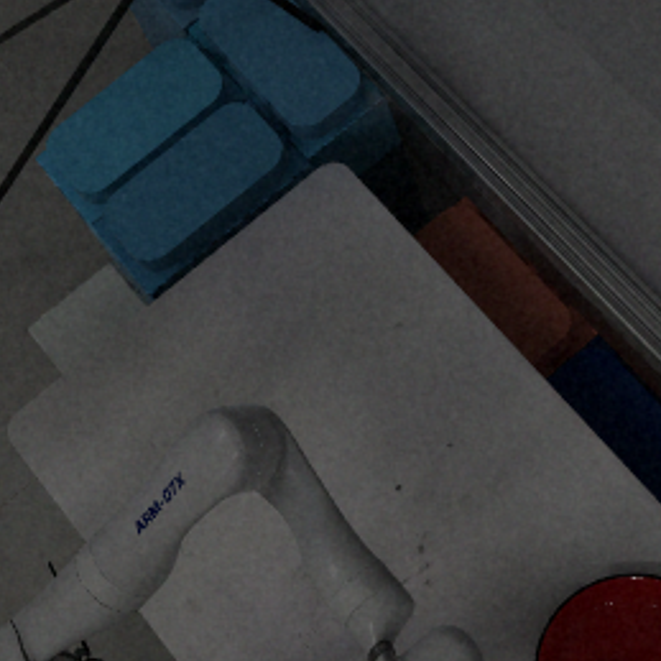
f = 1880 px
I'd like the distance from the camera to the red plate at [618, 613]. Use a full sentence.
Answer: The camera is separated from the red plate at [618, 613] by 230 centimeters.
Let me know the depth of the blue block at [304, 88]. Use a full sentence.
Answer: From the lens, the blue block at [304, 88] is about 270 centimeters away.
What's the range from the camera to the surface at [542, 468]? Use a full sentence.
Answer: From the viewpoint of this photo, the surface at [542, 468] is 239 centimeters away.
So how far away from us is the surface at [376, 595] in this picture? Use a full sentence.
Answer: The depth at the surface at [376, 595] is 185 centimeters.
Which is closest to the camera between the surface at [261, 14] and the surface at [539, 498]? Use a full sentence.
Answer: Of the surface at [539, 498] and the surface at [261, 14], the one nearer the lens is the surface at [539, 498].
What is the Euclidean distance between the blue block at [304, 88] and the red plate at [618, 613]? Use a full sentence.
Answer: From the blue block at [304, 88] to the red plate at [618, 613] it is 89 centimeters.
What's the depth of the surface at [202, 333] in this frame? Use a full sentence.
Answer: Looking through the camera, the surface at [202, 333] is about 254 centimeters away.
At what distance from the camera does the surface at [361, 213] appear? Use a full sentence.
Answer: From the lens, the surface at [361, 213] is about 256 centimeters away.
